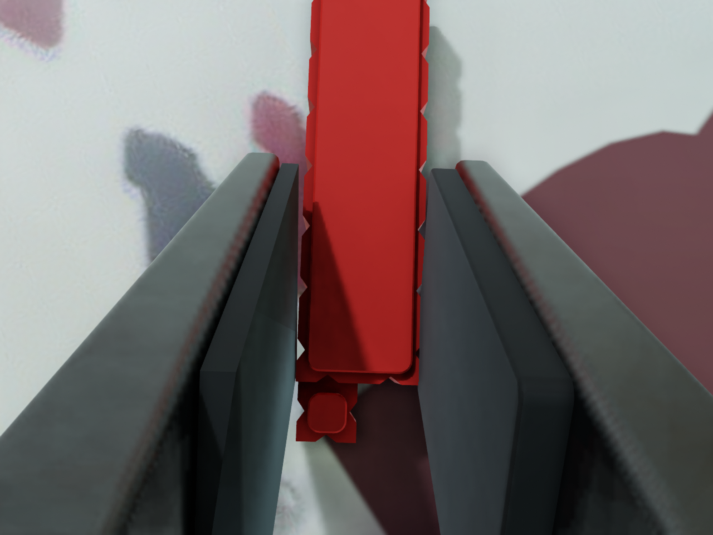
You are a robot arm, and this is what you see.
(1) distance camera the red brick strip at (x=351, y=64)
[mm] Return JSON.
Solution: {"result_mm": 96}
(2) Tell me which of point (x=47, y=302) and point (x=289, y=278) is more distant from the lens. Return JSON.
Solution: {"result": "point (x=47, y=302)"}
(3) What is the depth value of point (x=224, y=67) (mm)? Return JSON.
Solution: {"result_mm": 121}
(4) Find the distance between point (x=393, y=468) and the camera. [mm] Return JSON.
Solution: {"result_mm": 114}
